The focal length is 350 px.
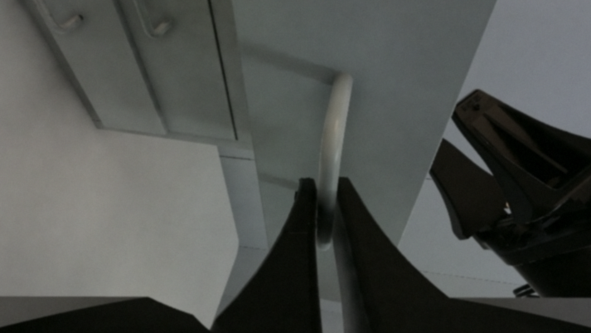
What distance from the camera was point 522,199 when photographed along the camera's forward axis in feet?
0.554

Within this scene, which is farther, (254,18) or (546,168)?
(546,168)

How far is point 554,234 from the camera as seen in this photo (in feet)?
0.598

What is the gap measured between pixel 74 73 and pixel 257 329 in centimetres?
37.2

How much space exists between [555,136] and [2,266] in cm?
42.9

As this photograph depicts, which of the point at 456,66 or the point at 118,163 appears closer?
the point at 456,66

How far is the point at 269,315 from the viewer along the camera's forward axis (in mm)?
70

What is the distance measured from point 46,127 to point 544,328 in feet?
1.347

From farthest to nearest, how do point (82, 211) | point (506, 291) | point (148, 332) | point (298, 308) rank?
point (506, 291)
point (82, 211)
point (298, 308)
point (148, 332)

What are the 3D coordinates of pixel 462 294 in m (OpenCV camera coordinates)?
(0.515, 0.393, 1.071)

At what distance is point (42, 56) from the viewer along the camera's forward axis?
324mm

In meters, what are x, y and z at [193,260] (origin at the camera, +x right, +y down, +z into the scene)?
(-0.212, 0.195, 0.732)

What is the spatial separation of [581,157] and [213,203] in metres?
0.714

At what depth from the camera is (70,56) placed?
1.049 ft

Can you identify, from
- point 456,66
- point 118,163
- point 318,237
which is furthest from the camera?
point 118,163

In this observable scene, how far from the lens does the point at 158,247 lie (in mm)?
582

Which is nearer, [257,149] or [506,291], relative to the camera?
[257,149]

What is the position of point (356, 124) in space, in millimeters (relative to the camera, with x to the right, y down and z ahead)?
(22, -15, 127)

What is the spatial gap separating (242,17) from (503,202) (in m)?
0.237

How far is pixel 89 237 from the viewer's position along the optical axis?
1.367 ft

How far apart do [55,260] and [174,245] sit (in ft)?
0.890

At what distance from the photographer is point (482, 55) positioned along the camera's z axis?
539 millimetres

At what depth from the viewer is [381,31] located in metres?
0.100
